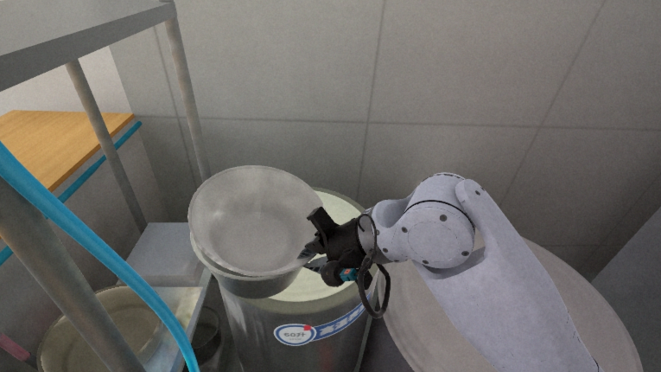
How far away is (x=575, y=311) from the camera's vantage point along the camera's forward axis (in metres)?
0.82

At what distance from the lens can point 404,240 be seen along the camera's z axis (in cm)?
33.0

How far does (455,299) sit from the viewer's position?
31.7 centimetres

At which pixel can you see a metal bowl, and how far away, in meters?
(265,207), 0.607 meters

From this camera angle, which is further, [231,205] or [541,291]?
[231,205]

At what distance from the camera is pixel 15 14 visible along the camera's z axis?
1.611 ft

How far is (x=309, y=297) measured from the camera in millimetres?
685

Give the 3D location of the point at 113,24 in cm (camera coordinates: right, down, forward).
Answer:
(-35.5, -26.3, 49.5)

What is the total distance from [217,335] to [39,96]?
3.746 feet

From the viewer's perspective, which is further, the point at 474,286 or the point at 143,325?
the point at 143,325

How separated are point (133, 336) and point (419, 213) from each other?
851 mm

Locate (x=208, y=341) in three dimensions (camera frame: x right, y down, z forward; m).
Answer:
(-0.421, 0.537, 1.046)

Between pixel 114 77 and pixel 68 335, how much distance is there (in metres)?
0.89

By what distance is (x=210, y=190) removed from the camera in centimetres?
52.4

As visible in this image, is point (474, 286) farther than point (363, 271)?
No

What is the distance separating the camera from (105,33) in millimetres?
477

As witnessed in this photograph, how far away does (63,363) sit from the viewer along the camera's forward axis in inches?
28.03

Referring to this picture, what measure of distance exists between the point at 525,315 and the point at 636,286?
1.82m
